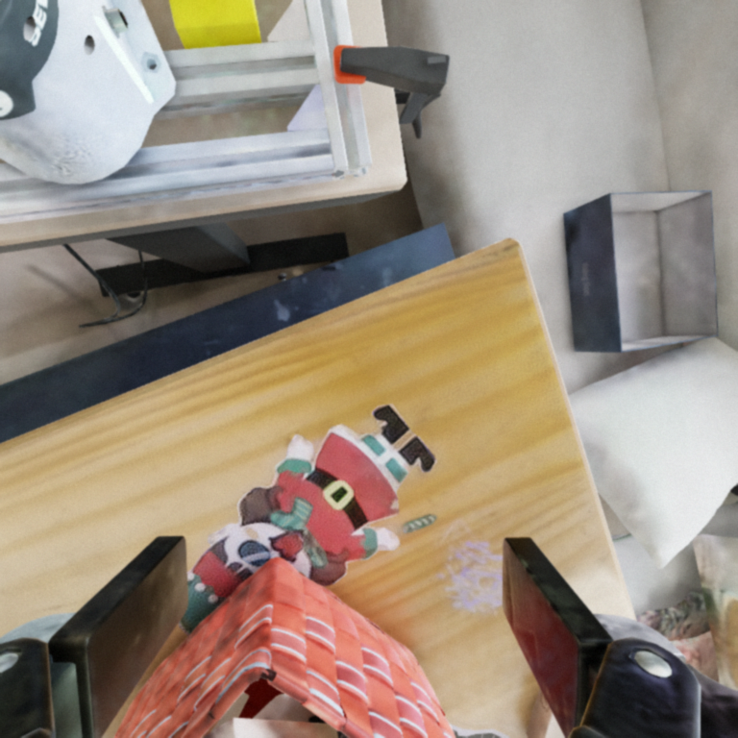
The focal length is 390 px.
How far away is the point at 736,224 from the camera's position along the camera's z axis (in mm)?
851

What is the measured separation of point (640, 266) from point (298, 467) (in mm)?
1009

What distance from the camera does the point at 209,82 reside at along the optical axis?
34.4 centimetres

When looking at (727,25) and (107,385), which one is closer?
(107,385)

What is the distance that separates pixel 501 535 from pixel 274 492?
0.139m

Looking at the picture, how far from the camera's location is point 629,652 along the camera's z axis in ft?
0.201

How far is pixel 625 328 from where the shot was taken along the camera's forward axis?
0.898 meters

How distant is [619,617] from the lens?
3.00 inches

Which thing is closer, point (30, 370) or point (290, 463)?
point (290, 463)

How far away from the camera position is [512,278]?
214 mm

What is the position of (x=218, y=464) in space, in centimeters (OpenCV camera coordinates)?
(-7.9, 5.0, 20.2)

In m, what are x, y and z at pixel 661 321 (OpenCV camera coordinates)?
(0.704, -0.114, 0.928)

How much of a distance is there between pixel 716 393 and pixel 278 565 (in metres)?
0.959

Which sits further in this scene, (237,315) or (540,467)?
(237,315)

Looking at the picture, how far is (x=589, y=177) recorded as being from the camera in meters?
0.847

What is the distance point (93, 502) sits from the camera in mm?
194

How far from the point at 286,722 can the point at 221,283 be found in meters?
1.051
